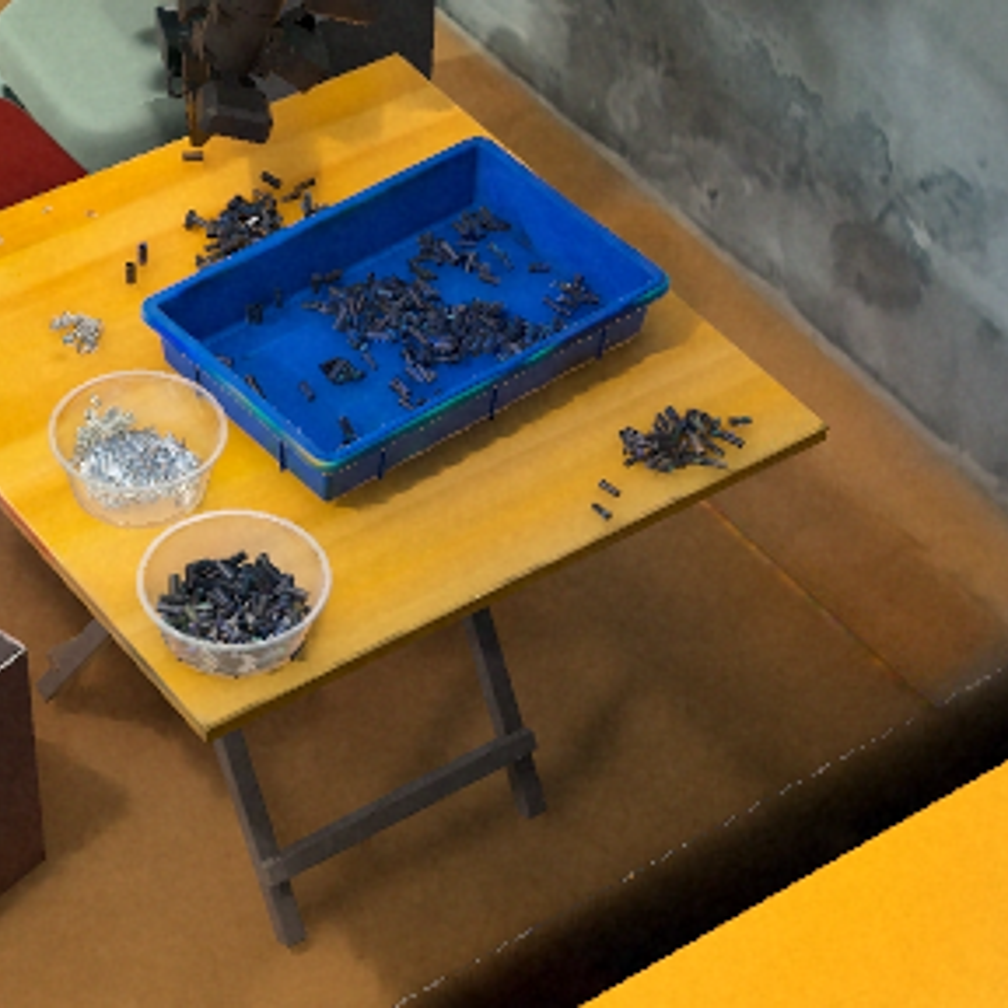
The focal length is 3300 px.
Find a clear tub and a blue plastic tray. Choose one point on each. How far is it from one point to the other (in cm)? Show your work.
Clear tub: at (124, 509), depth: about 253.3 cm
Blue plastic tray: at (222, 288), depth: about 270.2 cm
Difference in the image plane: about 19.2 cm
Depth difference = 270.2 - 253.3 = 16.9 cm
Straight-line distance = sqrt(difference in the image plane^2 + depth difference^2) = sqrt(19.2^2 + 16.9^2) = 25.6 cm
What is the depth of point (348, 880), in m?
2.958
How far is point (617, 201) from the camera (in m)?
3.658
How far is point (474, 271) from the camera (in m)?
2.796
